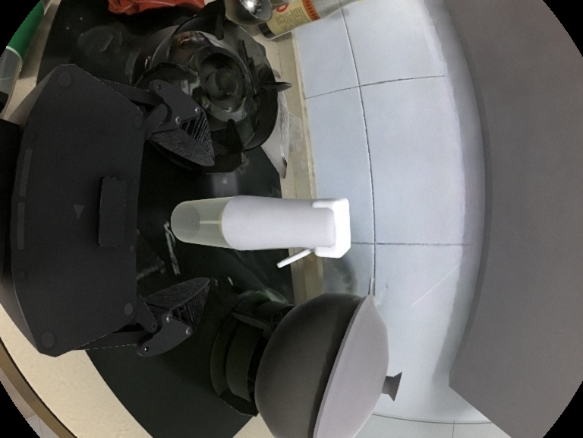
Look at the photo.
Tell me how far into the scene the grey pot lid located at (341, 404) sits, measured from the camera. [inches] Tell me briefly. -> Around 7.1 in.
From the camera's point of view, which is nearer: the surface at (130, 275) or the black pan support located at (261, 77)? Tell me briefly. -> The surface at (130, 275).
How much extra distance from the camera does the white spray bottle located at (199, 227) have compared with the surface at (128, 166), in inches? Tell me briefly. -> Roughly 5.6 in.
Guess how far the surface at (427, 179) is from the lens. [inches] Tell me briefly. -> Around 14.4 in.
